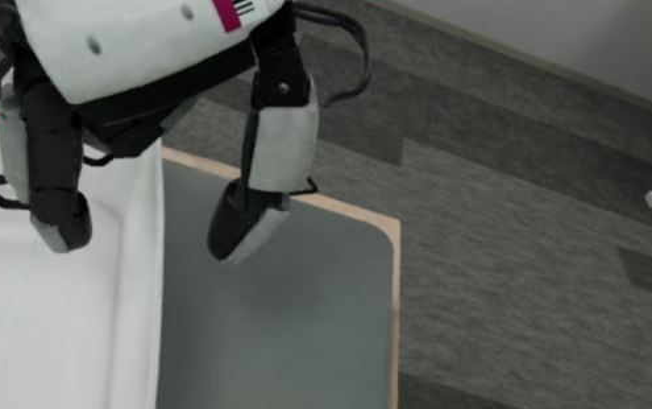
Query: The point at (279, 381) — depth?
Result: The camera is 36.4 centimetres from the point at (279, 381).
Query: The point at (452, 374) — depth?
Result: The camera is 143.9 centimetres from the point at (452, 374).
Query: The point at (364, 397) — depth?
Result: The camera is 37.3 centimetres from the point at (364, 397).
Query: The point at (231, 82) — depth?
Result: The camera is 212.5 centimetres from the point at (231, 82).
Query: The point at (563, 321) — depth?
Result: The camera is 171.1 centimetres from the point at (563, 321).
Query: The point at (177, 335) — depth?
Result: The camera is 36.6 centimetres from the point at (177, 335).
